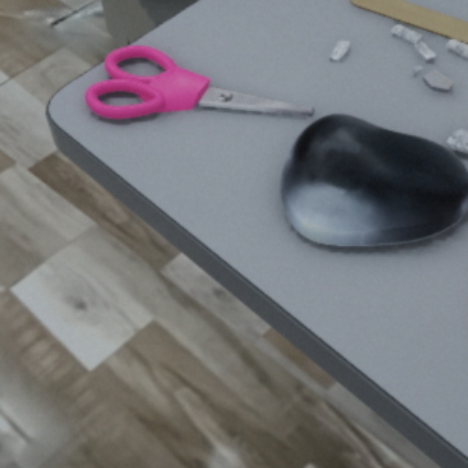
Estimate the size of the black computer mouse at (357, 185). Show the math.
Physical size ~ 10.0 cm
Edge pixels: (284, 163), (461, 218)
Size in the image = sqrt((461 - 284)**2 + (218 - 163)**2) = 185 px
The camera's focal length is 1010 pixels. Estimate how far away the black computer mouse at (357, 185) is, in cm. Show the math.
Distance = focal length * physical size / size in the image = 1010 * 10.0 / 185 = 54.6 cm
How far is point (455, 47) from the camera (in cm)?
64.2
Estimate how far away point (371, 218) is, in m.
0.527
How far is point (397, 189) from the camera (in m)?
0.529
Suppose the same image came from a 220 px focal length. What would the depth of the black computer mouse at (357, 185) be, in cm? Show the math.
Distance = focal length * physical size / size in the image = 220 * 10.0 / 185 = 11.9 cm
